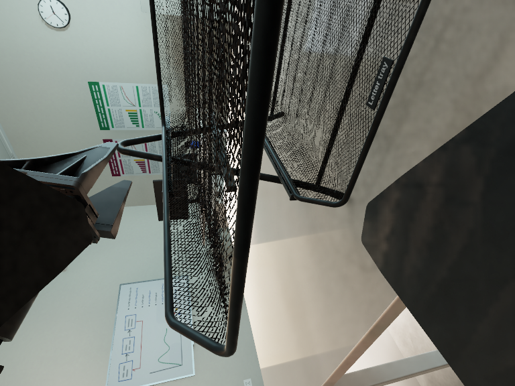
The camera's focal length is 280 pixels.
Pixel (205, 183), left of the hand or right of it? left
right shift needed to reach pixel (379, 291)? yep
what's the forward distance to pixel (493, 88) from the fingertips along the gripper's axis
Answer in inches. 5.0 inches
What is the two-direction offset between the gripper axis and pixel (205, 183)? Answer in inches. left 1.2 inches and down 1.4 inches
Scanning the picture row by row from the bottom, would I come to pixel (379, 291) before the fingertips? yep
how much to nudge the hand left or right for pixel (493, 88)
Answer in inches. right 6.4 inches
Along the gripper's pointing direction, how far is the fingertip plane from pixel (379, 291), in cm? 17.0 centimetres
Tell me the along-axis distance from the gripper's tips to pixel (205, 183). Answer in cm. 12.4 centimetres
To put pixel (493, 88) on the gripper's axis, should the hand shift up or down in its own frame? up
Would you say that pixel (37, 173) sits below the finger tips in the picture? nope
